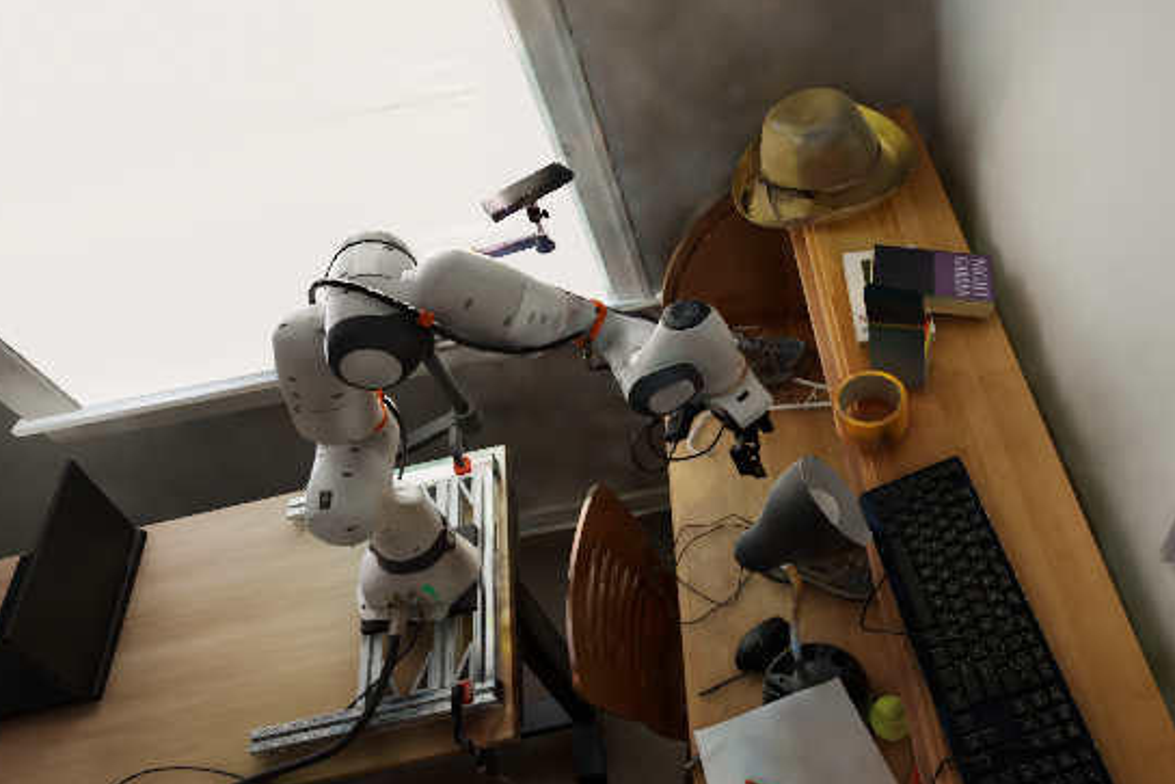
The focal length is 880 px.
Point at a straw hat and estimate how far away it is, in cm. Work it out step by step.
Location: (856, 154)
Edges: (793, 226), (858, 103)
Size in pixels = sqrt((858 - 793)^2 + (226 - 103)^2) = 139 px
Real size ≈ 21.6 cm
Distance = focal length * real size / size in pixels = 880 * 21.6 / 139 = 136.7 cm
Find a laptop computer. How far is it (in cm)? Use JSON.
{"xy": [65, 653], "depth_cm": 152.2}
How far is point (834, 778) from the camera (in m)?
1.272
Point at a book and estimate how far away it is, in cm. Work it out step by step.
Location: (940, 290)
Edges: (870, 274), (993, 287)
Size in pixels = sqrt((993 - 870)^2 + (287 - 274)^2) = 124 px
Real size ≈ 17.0 cm
Distance = focal length * real size / size in pixels = 880 * 17.0 / 124 = 120.6 cm
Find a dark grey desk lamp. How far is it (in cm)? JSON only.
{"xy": [793, 534], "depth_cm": 99.0}
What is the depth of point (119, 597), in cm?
168.9
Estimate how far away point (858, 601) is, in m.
1.459
